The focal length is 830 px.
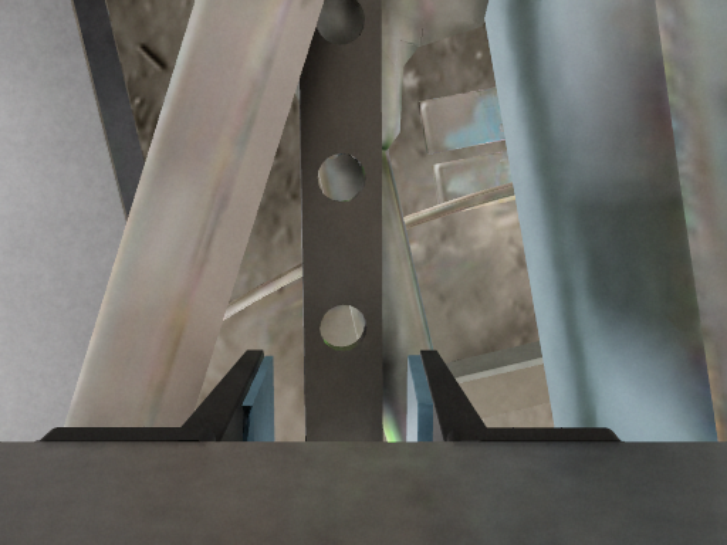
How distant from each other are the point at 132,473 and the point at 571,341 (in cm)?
15.9

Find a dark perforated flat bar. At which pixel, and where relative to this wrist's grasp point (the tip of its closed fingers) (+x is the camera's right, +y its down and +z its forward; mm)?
[328, 121], offset (-3, -69, -8)

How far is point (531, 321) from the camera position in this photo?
1.016m

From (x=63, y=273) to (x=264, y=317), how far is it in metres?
0.446

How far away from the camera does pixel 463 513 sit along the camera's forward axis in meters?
0.096

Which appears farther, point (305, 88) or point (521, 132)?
point (521, 132)

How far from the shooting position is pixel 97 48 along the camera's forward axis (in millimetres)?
674

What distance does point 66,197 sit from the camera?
532 mm

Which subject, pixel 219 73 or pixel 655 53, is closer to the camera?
pixel 655 53

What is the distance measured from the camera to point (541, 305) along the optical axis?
261 mm

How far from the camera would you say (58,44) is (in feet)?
1.703

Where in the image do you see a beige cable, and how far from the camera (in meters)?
(439, 209), 0.776 meters

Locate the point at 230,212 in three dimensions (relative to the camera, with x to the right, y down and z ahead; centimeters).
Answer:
(-2.9, -1.3, 18.3)

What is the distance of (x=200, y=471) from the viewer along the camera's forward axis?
4.26 inches

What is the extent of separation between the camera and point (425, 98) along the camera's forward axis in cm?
96.5

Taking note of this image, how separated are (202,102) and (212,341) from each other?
52mm

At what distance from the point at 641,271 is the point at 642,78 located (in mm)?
43

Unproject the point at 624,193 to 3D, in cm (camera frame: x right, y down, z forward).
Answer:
(5.6, -1.7, 17.9)

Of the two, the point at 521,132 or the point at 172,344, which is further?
the point at 521,132
